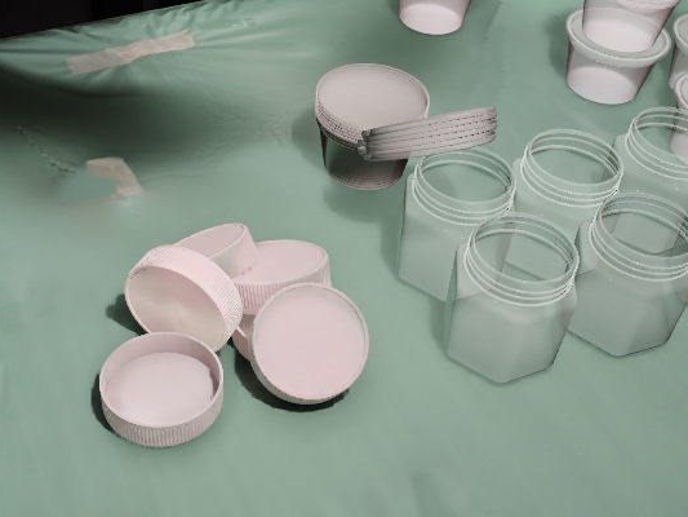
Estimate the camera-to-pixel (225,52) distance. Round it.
About 27 inches.
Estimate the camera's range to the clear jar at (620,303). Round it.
About 19 inches.
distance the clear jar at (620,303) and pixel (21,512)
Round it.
About 12 inches.
